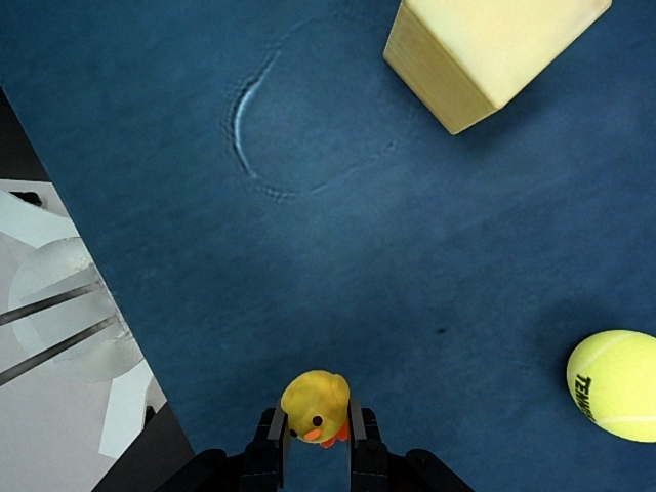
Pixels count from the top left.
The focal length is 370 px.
The yellow rubber duck seen at (327, 406) is how far from the camera, in cm?
Its depth is about 16.8cm.

In three-dimensional space, how far apart are the yellow rubber duck seen at (327, 406) and the spot at (354, 431), in cm?
About 1.6cm, straight-line.

Report the depth value at the spot at (513, 43). Answer in cm.
Estimated at 17.7cm.

How far into the scene is the spot at (615, 344), counting from the camera, in cm?
Looks like 22.5cm.

Is the spot at (648, 425) or is the spot at (601, 0) the farther one from the camera?
The spot at (648, 425) is more distant.

Identify whichever of the spot at (11, 147) and the spot at (354, 431) lies farther from the camera.
The spot at (11, 147) is more distant.

